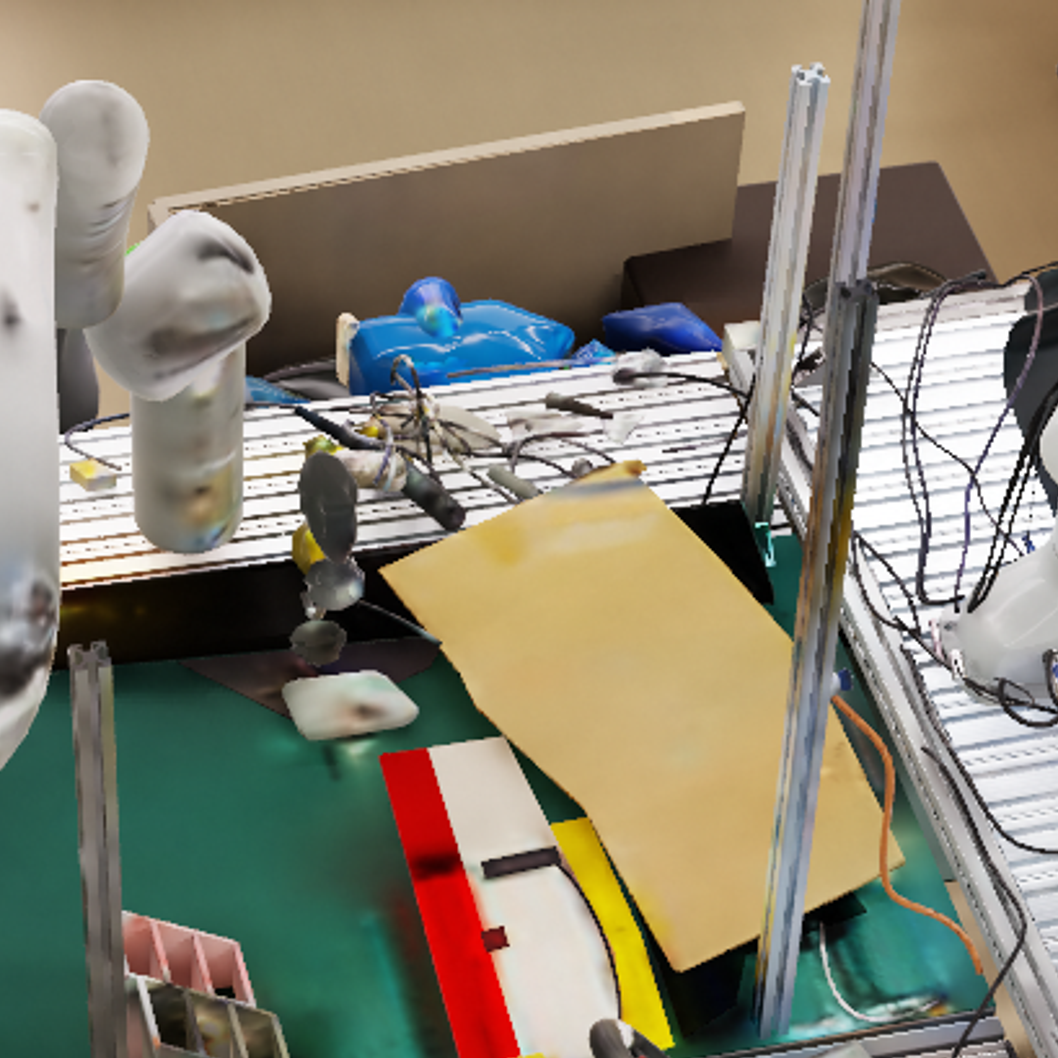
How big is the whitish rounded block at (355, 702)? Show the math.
True span ≈ 11.8 cm
Edge pixels: (289, 712), (405, 696)
Span in pixels = √((405 - 289)² + (712 - 696)²) = 117 px
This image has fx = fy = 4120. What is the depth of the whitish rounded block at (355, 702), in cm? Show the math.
Depth = focal length × true span / span in pixels = 4120 × 11.8 / 117 = 415.5 cm
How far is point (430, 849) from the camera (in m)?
4.065
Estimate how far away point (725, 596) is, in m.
4.258
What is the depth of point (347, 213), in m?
4.872
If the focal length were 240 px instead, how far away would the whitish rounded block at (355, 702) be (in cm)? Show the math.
Depth = focal length × true span / span in pixels = 240 × 11.8 / 117 = 24.2 cm
